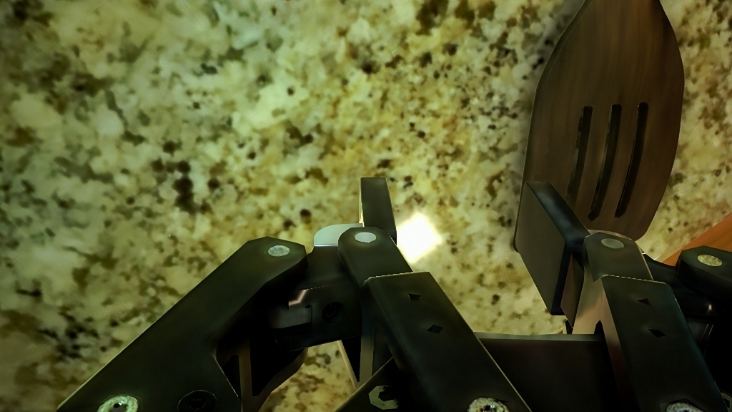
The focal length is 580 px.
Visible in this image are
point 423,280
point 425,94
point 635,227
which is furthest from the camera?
point 635,227

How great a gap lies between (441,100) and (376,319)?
0.171 meters

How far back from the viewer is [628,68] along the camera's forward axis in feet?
0.815

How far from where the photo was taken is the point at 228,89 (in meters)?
0.233

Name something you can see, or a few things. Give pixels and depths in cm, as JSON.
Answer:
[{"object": "dark slotted wooden turner", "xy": [610, 43], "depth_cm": 24.3}]

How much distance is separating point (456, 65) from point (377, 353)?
6.84 inches

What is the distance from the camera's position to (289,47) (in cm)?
23.3

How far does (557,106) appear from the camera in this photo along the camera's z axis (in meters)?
0.247

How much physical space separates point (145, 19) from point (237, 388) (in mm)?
164

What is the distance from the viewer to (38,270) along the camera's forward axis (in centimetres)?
24.1

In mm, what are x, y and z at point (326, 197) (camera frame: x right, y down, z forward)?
(-17, -4, 257)

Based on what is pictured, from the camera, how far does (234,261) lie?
0.114 meters

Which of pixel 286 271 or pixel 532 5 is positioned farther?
pixel 532 5

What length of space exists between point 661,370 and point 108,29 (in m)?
0.211

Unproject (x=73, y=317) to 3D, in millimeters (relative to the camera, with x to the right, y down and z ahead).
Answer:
(-126, 48, 251)

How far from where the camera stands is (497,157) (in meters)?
0.269

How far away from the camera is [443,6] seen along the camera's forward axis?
240 mm

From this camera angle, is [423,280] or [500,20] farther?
[500,20]
